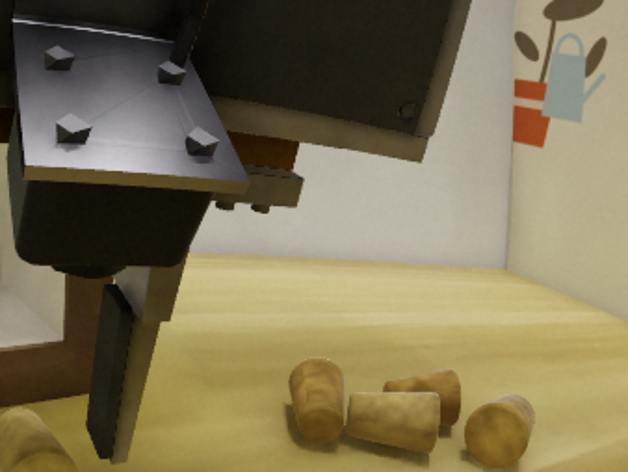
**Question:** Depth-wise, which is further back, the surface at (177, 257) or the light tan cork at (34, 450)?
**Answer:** light tan cork at (34, 450)

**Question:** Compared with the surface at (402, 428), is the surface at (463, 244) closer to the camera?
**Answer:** No.

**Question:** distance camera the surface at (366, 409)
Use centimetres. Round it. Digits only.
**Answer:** 20

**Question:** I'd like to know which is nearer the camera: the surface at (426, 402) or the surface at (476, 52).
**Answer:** surface at (426, 402)

